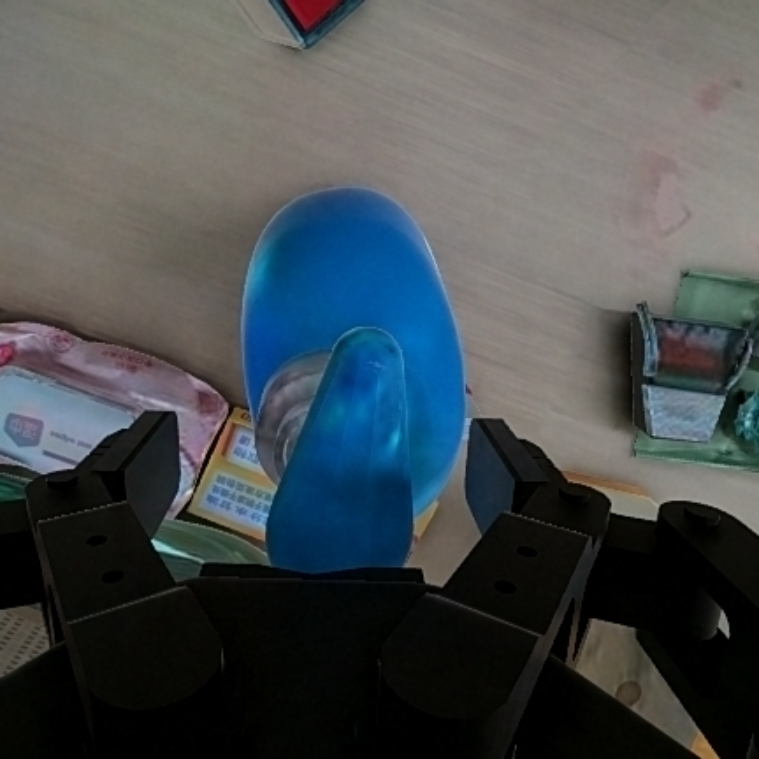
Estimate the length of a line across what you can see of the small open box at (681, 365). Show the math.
Physical span ≈ 7.3 cm
Opposite edges: (661, 439), (694, 320)
Span in pixels = √((694 - 661)² + (439 - 320)²) = 123 px
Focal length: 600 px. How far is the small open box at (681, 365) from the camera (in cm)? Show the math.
Distance from the camera = focal length × physical span / span in pixels = 600 × 7.3 / 123 = 35.6 cm
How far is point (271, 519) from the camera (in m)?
0.112
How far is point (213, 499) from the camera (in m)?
0.391
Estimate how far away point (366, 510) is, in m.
0.106
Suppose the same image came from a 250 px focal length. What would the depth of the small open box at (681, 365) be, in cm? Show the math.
Distance from the camera = focal length × physical span / span in pixels = 250 × 7.3 / 123 = 14.8 cm
